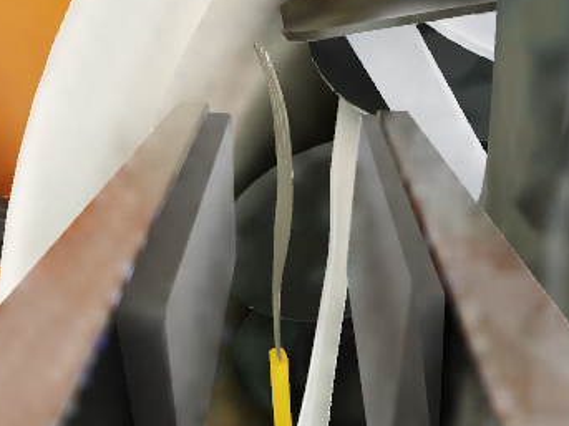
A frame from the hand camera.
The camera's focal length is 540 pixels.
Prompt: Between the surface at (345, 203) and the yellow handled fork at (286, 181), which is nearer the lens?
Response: yellow handled fork at (286, 181)

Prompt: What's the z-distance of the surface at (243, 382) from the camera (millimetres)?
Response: 160

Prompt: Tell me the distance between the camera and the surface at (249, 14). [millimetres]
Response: 93

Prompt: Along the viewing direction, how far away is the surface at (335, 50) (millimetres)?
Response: 140

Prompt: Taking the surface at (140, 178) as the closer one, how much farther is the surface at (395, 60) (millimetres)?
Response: 65

